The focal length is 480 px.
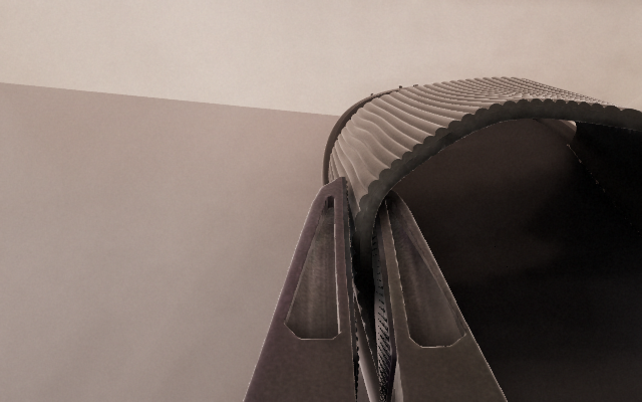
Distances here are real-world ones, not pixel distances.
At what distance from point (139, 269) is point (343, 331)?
0.136 m

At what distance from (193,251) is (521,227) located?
0.125m

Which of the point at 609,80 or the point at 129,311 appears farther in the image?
the point at 609,80

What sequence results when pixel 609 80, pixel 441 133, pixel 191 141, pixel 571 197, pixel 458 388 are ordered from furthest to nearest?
pixel 191 141
pixel 609 80
pixel 571 197
pixel 441 133
pixel 458 388

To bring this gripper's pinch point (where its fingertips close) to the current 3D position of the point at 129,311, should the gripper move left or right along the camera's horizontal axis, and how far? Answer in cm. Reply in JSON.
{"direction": "left", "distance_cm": 7.8}

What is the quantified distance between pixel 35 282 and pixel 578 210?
0.652ft

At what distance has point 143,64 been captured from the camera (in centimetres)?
30.6

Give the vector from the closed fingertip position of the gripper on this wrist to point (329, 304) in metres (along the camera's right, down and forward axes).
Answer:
(-0.007, 0.020, -0.034)

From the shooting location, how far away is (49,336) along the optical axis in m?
0.166

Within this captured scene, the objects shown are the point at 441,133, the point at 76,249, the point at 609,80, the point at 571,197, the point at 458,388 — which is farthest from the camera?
the point at 609,80

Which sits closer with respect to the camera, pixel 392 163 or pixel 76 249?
pixel 392 163

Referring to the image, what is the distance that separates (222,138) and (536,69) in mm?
167

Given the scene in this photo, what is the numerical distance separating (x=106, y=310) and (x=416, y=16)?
0.191 meters

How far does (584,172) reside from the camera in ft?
0.538

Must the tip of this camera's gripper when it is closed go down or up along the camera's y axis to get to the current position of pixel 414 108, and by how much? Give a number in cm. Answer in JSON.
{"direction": "up", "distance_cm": 2.4}

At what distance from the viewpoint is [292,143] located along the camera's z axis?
0.857 feet

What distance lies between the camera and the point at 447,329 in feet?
0.262

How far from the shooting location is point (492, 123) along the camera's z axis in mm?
99

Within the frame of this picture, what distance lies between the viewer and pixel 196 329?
165 mm

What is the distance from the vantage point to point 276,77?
28.2cm

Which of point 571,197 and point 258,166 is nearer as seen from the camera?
point 571,197

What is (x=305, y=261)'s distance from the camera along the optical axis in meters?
0.093

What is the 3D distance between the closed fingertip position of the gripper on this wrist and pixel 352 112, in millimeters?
92

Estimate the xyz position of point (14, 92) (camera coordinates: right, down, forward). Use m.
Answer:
(-0.217, -0.076, 0.339)

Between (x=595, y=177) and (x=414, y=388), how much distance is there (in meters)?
0.128

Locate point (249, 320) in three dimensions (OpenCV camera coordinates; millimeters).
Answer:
(-25, 41, 167)

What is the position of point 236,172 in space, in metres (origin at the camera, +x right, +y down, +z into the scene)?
(-0.043, -0.014, 0.242)
